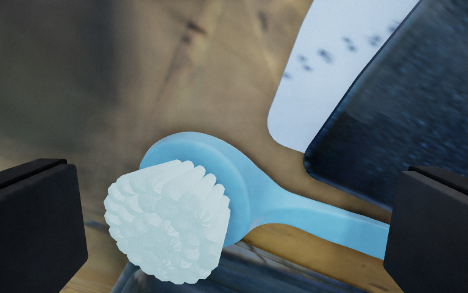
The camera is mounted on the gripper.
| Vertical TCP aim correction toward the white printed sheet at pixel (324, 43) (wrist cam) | up |
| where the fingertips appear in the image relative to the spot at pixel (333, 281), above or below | above |
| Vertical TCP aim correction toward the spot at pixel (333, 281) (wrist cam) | down |
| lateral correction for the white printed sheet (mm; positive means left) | -24 |
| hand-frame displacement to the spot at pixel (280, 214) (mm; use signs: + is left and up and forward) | (-15, -10, 21) |
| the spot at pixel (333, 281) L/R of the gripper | right |
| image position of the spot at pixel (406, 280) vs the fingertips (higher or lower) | lower |
